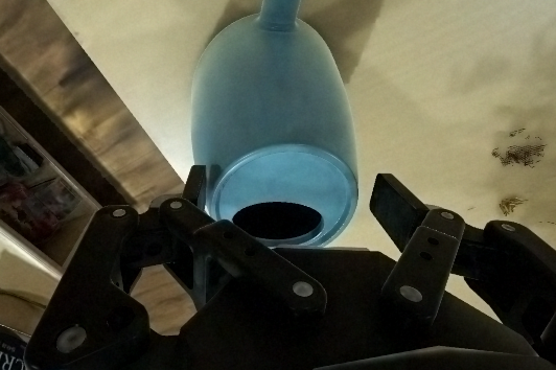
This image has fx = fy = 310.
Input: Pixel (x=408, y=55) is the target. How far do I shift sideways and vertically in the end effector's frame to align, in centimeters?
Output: 13.1 centimeters to the right, 4.9 centimeters up
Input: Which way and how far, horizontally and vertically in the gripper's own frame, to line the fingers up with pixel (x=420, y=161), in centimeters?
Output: 17.9 centimeters to the right, 6.4 centimeters down
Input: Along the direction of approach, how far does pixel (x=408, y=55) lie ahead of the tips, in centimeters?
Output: 14.9 centimeters
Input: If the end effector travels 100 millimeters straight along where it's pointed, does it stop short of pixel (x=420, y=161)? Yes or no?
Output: yes
